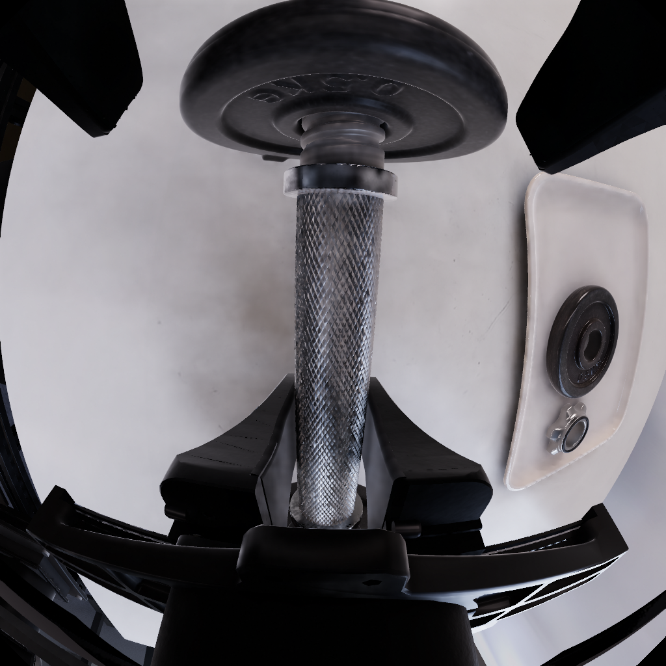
**Question:** Vertical offset of the silver nut at (571,420) w.r.t. gripper axis, end-effector frame.
A: 8 cm down B: 8 cm up
**Answer:** A

**Question:** Side offset from my fingertips to the silver nut at (571,420)?
A: 20 cm left B: 20 cm right
**Answer:** B

**Question:** Depth to the silver nut at (571,420), please.
A: 30 cm B: 14 cm C: 20 cm D: 9 cm
**Answer:** C

